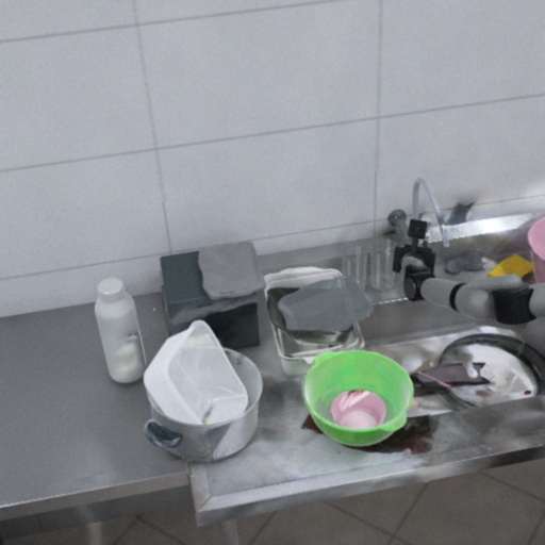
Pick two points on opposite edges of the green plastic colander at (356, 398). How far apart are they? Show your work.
True size ≈ 24.1 cm
Endpoints: (303, 398), (412, 398)
Size in the image = 412 − 303 = 109 px
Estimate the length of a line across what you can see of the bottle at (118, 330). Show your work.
True size ≈ 9.3 cm
Endpoints: (100, 334), (139, 326)
Size in the image = √((139 − 100)² + (334 − 326)²) = 40 px
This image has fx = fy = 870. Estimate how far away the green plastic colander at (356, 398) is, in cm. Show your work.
Depth = focal length × true size / size in the image = 870 × 24.1 / 109 = 192.4 cm
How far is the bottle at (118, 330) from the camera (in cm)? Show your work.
Depth = focal length × true size / size in the image = 870 × 9.3 / 40 = 202.3 cm
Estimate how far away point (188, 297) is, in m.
2.116
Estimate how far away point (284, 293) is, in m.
2.318
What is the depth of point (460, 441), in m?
1.962
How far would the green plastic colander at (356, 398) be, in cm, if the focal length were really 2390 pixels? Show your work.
Depth = focal length × true size / size in the image = 2390 × 24.1 / 109 = 528.4 cm
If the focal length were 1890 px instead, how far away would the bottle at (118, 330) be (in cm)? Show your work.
Depth = focal length × true size / size in the image = 1890 × 9.3 / 40 = 439.4 cm
